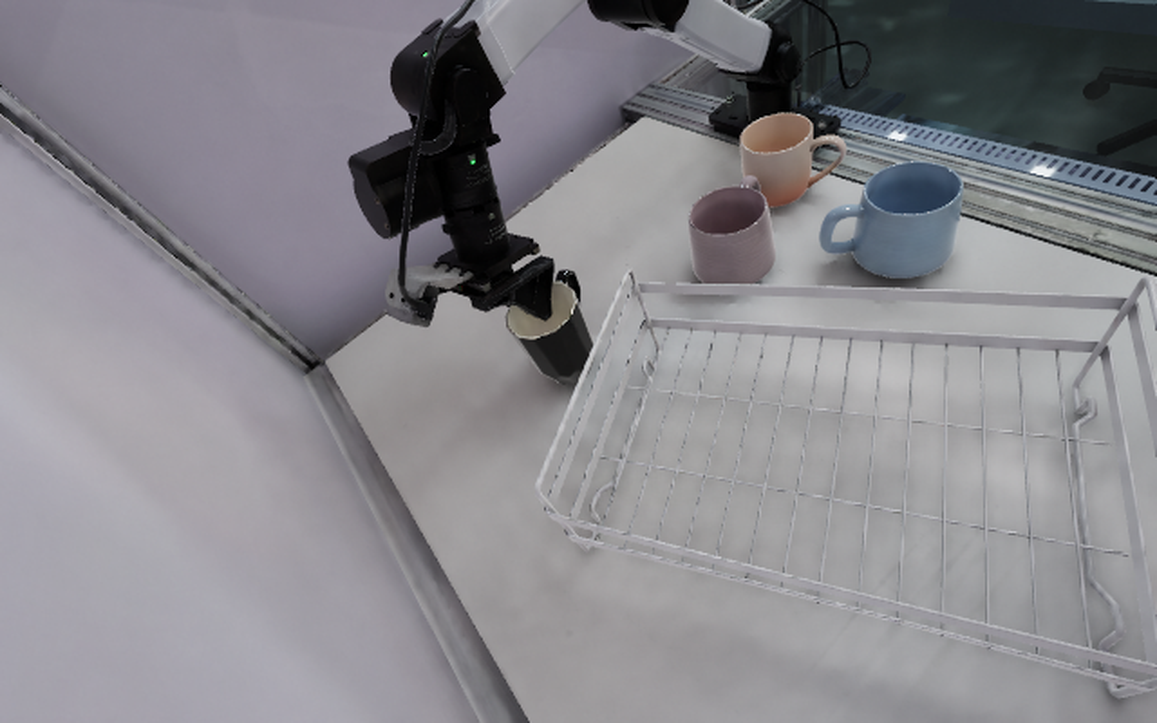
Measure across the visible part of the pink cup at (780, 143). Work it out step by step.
Physical span ≈ 11.4 cm
Edge pixels: (759, 119), (815, 183)
Span in the image = sqrt((815 - 759)^2 + (183 - 119)^2) = 85 px
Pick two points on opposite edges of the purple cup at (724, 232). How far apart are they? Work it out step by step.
Physical span ≈ 9.5 cm
Edge pixels: (689, 238), (771, 226)
Span in the image = sqrt((771 - 689)^2 + (238 - 226)^2) = 83 px
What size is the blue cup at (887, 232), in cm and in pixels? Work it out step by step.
Physical span ≈ 12.3 cm
Edge pixels: (880, 274), (900, 162)
Span in the image = sqrt((900 - 880)^2 + (274 - 162)^2) = 114 px
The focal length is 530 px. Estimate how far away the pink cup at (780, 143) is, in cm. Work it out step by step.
Depth = focal length * physical span / span in the image = 530 * 11.4 / 85 = 71.1 cm
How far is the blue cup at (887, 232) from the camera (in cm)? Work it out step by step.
Depth = focal length * physical span / span in the image = 530 * 12.3 / 114 = 57.2 cm
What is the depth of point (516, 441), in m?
0.641
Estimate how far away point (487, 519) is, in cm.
59.1
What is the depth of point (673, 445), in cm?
57.2
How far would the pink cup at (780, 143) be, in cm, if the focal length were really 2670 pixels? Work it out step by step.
Depth = focal length * physical span / span in the image = 2670 * 11.4 / 85 = 358.1 cm
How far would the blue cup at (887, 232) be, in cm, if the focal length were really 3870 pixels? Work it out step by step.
Depth = focal length * physical span / span in the image = 3870 * 12.3 / 114 = 417.6 cm
